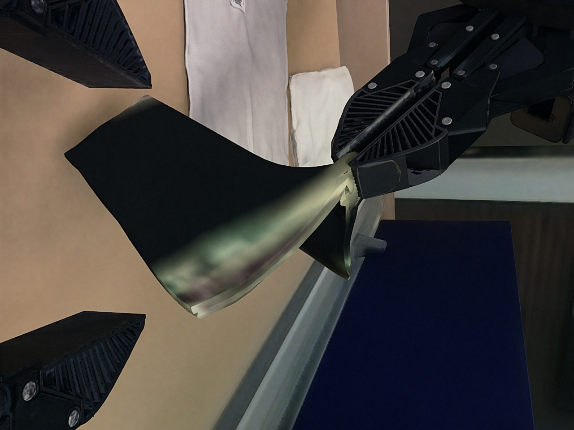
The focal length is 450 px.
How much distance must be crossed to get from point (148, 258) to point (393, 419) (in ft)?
1.74

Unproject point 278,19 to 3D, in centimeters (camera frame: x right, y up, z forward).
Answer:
(-1.4, 32.1, 74.8)

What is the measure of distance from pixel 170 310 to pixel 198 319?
6.3cm

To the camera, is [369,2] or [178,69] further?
[369,2]

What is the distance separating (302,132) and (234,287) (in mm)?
679

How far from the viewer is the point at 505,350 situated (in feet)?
2.30

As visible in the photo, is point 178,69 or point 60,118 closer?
point 60,118

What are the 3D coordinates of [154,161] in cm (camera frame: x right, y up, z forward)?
(-7.4, 3.0, 25.4)

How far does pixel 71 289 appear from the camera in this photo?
38.4 cm

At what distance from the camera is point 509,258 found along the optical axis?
92.6 cm

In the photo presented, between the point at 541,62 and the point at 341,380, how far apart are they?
1.914 feet

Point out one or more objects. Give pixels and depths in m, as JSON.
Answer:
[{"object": "black towel", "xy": [219, 206], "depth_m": 0.220}]

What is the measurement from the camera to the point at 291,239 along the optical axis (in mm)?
201

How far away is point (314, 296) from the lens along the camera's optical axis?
2.801 feet

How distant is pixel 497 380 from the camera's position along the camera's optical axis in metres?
0.65

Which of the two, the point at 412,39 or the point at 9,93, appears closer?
the point at 412,39

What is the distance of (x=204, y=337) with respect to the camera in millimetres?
583

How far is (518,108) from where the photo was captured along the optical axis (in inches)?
8.92
